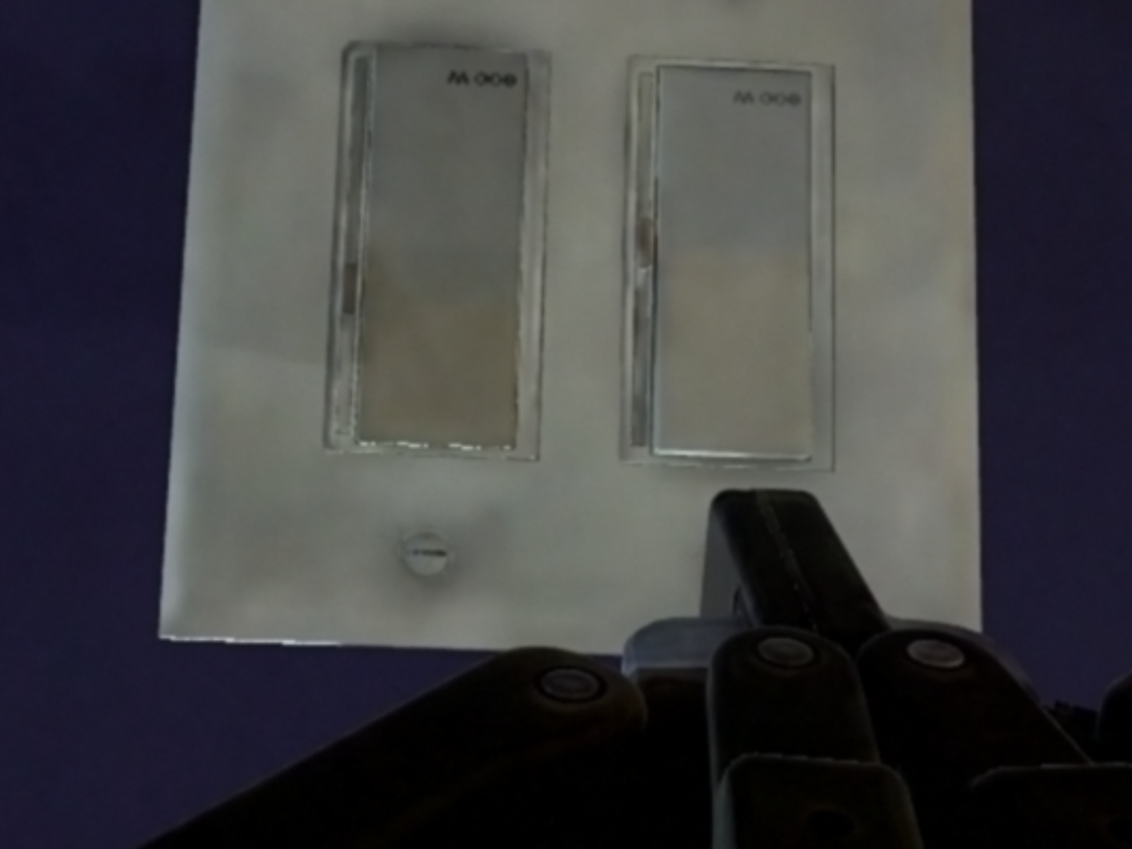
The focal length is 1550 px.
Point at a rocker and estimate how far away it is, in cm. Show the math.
Position in the image: (454, 116)
Edges: (434, 446), (450, 48)
Size in pixels = √((450 - 434)² + (446 - 48)²) = 398 px
Real size ≈ 6.3 cm
Depth = focal length · real size / size in pixels = 1550 · 6.3 / 398 = 24.5 cm
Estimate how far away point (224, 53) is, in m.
0.250
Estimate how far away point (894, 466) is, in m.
0.243
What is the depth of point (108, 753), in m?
0.234
